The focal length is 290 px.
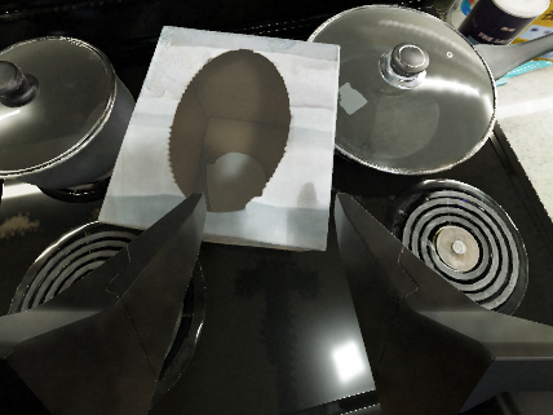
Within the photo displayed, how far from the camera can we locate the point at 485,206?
1.295 feet

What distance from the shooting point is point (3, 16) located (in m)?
0.36

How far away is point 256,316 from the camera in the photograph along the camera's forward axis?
391 millimetres

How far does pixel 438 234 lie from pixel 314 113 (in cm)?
31.9

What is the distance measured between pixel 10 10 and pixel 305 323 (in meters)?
0.58

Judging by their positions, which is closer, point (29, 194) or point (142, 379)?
point (142, 379)

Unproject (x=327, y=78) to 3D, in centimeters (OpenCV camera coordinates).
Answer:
(3.0, -7.8, 15.3)

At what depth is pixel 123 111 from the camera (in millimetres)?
362

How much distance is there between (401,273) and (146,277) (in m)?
0.06

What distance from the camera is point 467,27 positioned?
422 millimetres

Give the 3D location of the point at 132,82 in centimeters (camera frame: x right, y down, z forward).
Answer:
(-23.5, -21.6, 44.4)

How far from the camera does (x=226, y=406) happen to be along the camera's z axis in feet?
1.24

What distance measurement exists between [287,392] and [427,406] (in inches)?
13.84

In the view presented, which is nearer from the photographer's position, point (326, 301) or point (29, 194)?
point (326, 301)

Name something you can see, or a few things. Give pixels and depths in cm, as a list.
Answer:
- frying pan glass lid (407, 119): 32.8 cm
- grey frying pan (512, 56): 35.8 cm
- tissue box (187, 131): 14.9 cm

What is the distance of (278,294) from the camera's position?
39.5 cm

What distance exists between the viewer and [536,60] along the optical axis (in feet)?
1.60
